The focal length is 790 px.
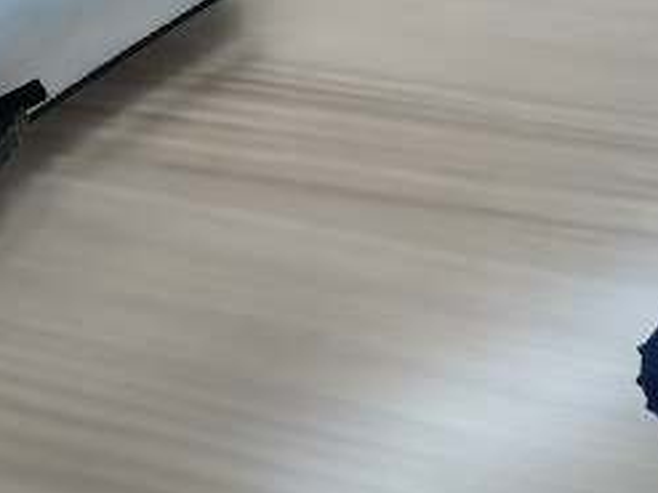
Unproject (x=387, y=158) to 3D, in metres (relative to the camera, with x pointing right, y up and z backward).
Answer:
(0.013, 0.019, -0.174)

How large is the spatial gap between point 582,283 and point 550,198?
21 millimetres

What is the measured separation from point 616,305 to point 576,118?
4.9cm

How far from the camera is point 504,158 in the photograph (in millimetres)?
176

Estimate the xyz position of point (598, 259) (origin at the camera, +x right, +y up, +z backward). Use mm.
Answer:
(53, -2, -162)

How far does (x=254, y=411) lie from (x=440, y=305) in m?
0.041

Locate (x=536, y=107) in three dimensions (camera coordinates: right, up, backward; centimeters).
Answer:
(4.8, 3.2, -18.5)

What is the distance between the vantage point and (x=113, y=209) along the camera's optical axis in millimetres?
162

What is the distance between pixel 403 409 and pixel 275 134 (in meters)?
0.069

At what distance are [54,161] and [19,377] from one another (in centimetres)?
5.1

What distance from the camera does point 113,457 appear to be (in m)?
0.134

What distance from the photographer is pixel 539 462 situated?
0.454 feet

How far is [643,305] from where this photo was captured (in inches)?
6.18

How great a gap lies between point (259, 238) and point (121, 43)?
5.2 cm

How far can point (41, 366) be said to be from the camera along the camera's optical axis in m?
0.142

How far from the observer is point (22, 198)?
0.533 ft

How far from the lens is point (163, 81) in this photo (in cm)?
18.4

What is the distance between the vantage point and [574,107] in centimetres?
18.6
